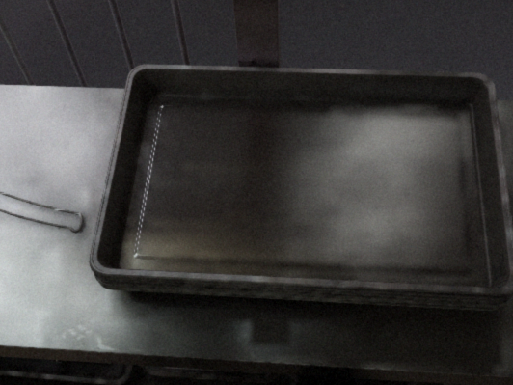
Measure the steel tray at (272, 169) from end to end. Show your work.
Real size ~ 60.6 cm
Edges: (109, 165), (507, 185)
Size in the image = sqrt((507 - 109)**2 + (185 - 165)**2) = 399 px
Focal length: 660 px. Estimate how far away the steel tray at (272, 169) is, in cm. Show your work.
Distance from the camera = focal length * real size / size in the image = 660 * 60.6 / 399 = 100.2 cm
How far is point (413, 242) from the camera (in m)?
0.977
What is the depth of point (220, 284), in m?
0.920
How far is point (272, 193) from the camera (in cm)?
102.7
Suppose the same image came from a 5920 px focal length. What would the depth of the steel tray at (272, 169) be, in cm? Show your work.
Distance from the camera = focal length * real size / size in the image = 5920 * 60.6 / 399 = 899.1 cm
